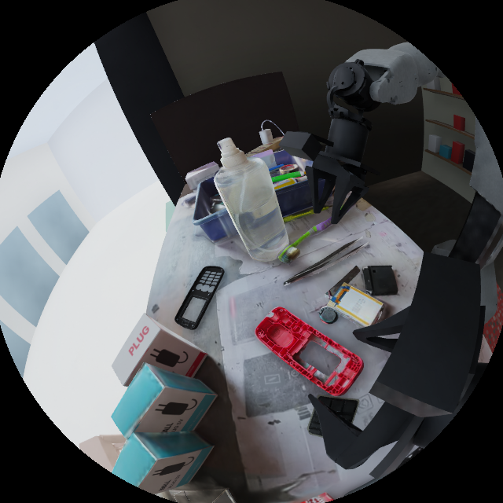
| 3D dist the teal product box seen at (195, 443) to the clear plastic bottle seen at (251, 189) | 28.4 cm |
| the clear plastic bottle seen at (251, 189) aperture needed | 6.8 cm |
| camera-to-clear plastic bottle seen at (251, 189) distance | 20.2 cm |
